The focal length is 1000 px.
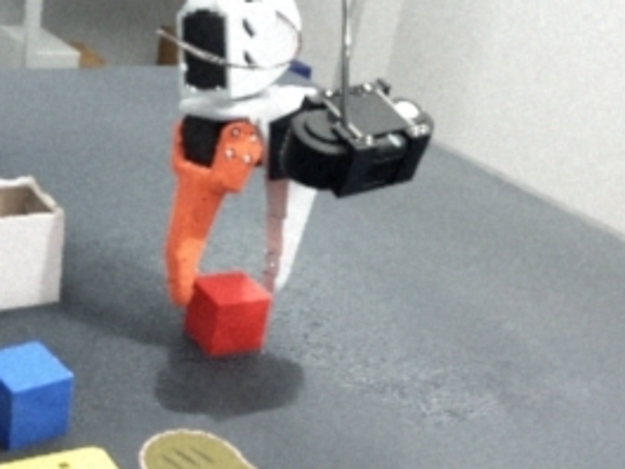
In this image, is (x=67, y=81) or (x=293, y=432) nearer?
(x=293, y=432)

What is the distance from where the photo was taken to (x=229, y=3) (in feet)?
1.444

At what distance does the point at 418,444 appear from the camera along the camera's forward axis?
45.6 cm

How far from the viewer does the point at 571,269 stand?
0.681 m

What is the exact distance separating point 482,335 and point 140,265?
0.633ft

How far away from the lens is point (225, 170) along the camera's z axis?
0.455 meters

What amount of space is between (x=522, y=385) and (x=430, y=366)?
0.150ft

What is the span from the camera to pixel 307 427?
449mm

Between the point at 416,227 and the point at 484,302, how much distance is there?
106 millimetres

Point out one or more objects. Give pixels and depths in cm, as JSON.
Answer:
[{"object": "red cube", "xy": [232, 324], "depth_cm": 48.7}, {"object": "blue cube", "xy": [24, 401], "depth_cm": 38.1}]

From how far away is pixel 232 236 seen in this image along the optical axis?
626mm

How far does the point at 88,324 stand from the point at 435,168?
15.95 inches

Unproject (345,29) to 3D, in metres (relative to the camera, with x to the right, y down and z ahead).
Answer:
(0.012, -0.084, 0.417)

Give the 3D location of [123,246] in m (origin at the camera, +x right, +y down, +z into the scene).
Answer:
(-0.112, 0.007, 0.583)

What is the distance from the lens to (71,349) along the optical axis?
0.466 metres

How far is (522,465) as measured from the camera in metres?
0.459
